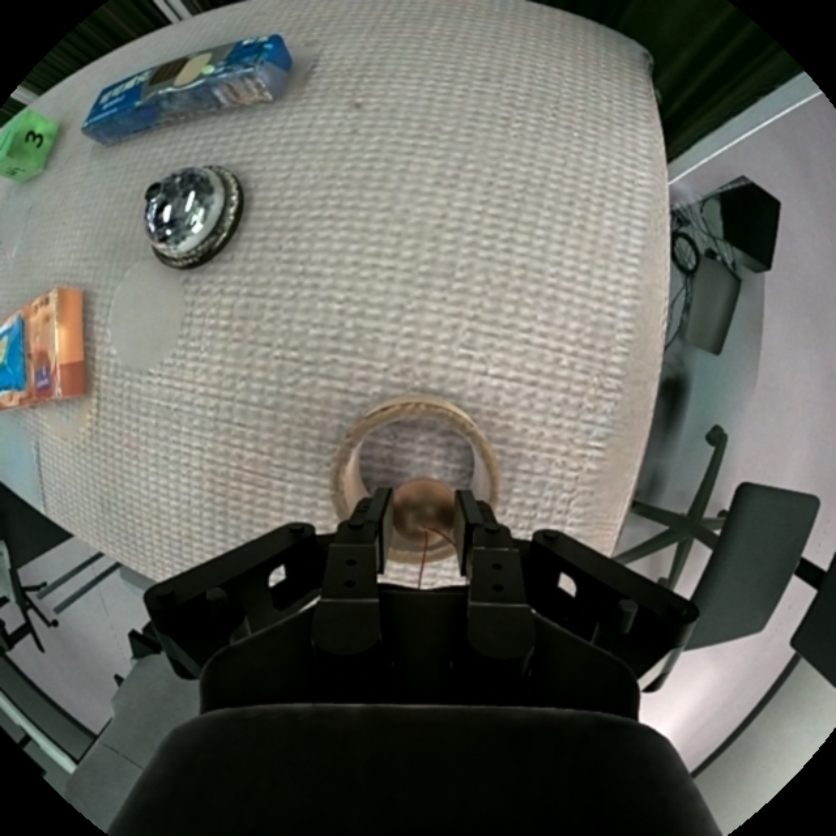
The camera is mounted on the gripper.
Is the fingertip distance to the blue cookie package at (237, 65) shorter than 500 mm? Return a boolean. True
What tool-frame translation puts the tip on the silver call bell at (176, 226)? 160 mm left, 160 mm up and 46 mm forward from the fingertips.
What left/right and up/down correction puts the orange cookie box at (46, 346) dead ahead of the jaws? It needs 325 mm left and 96 mm up.
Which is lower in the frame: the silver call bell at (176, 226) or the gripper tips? In the frame, the gripper tips appear lower than the silver call bell at (176, 226).
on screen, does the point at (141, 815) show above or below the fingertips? The point at (141, 815) appears below the fingertips in the photo.
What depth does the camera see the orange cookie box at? It's roughly 186 mm from the lens.
